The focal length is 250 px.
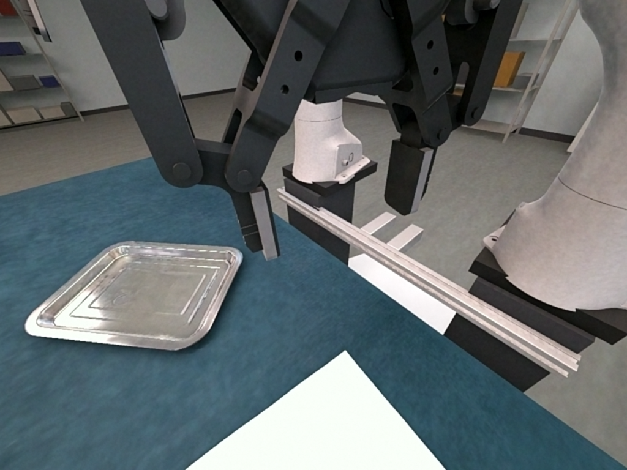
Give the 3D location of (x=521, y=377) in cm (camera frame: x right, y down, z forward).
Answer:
(34.4, 23.5, 40.4)

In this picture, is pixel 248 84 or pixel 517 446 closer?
pixel 248 84

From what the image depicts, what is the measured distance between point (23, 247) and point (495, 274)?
0.849m

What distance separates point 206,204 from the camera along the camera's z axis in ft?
1.909

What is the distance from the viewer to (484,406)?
0.256 meters

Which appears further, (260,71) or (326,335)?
(326,335)

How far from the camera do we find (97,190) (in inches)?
25.74

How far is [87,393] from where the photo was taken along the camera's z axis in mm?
277

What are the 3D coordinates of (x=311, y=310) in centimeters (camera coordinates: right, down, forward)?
(-0.3, 10.8, 35.1)

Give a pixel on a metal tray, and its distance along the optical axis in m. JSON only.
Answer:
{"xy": [132, 311], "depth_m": 0.354}

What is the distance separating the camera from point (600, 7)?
226 millimetres

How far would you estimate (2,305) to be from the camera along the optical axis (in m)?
0.375

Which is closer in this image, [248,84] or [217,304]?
[248,84]

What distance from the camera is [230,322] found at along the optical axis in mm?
340

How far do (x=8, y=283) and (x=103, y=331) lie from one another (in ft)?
0.826

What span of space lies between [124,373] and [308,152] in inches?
19.83

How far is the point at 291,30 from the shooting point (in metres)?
0.063

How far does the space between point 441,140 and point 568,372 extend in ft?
1.340
